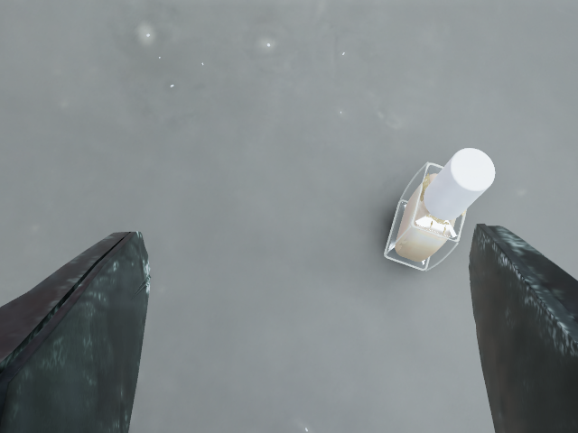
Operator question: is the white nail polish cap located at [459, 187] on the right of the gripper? Yes.
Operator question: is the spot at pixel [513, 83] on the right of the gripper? Yes.
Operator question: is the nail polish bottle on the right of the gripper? Yes.
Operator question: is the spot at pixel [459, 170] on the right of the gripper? Yes.
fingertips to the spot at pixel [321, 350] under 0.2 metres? Yes.
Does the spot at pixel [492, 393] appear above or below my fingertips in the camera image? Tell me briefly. The spot at pixel [492, 393] appears below the fingertips in the camera image.
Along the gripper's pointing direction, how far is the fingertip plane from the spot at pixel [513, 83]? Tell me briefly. Looks like 0.164 metres.
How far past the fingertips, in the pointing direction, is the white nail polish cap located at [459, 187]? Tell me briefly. About 0.070 metres along the axis.
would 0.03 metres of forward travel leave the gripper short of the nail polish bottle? Yes.
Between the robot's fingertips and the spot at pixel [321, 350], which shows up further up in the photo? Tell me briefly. The robot's fingertips are further up in the photo.
